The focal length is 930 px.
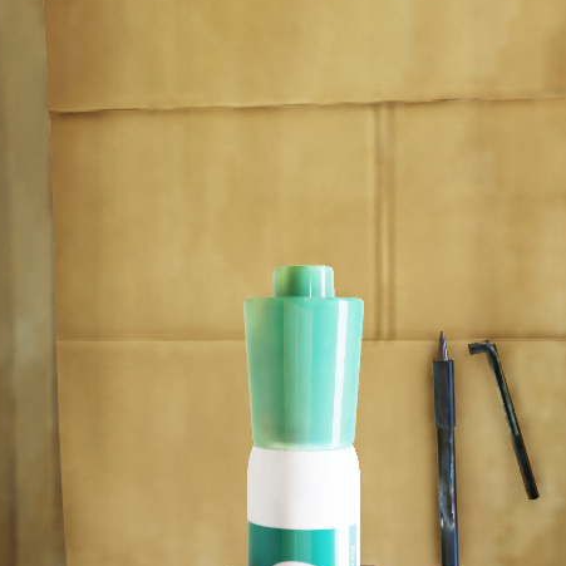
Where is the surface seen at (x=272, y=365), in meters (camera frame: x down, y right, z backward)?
(0.013, -0.002, -0.140)

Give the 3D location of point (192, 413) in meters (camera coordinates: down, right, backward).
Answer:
(0.065, -0.045, -0.459)

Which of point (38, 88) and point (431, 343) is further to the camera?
point (431, 343)

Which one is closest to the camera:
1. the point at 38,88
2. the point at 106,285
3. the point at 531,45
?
the point at 38,88

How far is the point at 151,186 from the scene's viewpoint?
0.463m

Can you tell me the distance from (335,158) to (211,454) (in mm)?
157

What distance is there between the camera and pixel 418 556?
17.66 inches

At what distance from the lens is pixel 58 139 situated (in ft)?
1.534

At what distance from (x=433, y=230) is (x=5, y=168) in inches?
7.98

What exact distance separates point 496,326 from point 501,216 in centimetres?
5.2

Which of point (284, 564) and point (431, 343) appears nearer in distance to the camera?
point (284, 564)

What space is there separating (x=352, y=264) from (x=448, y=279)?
0.153 ft

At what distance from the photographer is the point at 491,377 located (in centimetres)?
44.3

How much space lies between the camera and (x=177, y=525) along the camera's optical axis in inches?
18.17

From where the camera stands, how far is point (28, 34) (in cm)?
36.5

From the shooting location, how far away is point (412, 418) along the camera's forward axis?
44.7 centimetres

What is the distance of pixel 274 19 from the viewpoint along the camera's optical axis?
45.0cm
